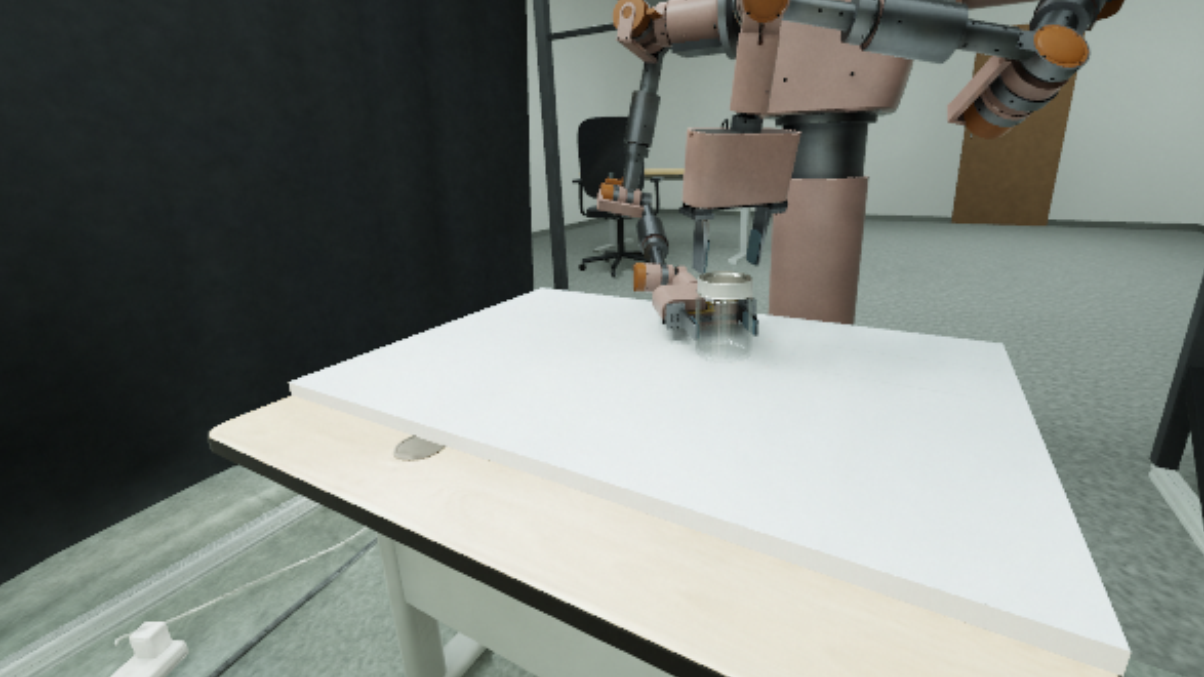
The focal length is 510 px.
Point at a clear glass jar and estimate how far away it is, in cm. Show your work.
Pixel: (735, 337)
Edge pixels: (724, 300), (724, 362)
Apparent span = 362 - 300 = 62 px
True span ≈ 8.3 cm
Distance from the camera = focal length · true span / apparent span = 510 · 8.3 / 62 = 68.3 cm
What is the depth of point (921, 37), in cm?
53.5
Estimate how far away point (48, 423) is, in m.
1.004
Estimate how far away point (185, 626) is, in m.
0.987
